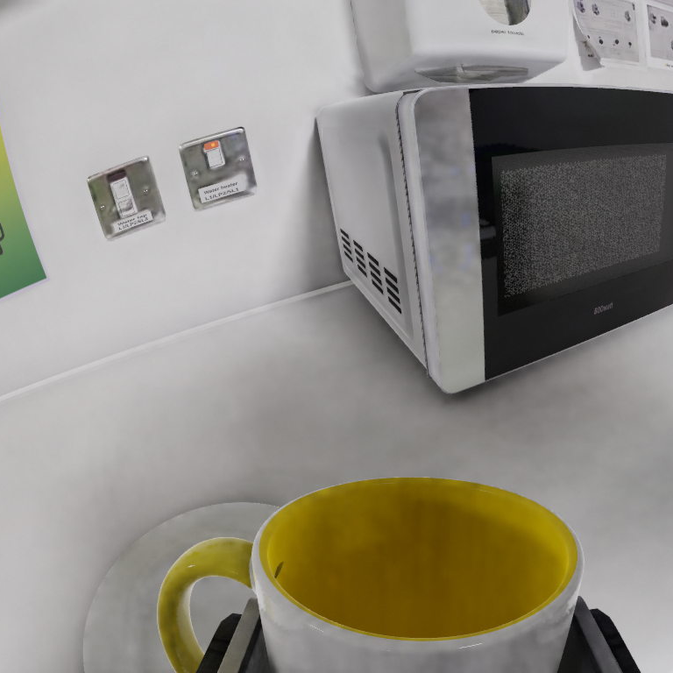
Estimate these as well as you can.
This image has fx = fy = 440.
sideways move to the microwave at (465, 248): 43 mm to the right
depth at the microwave: 311 mm
the microwave vertical misalignment, end effector frame: 115 mm up
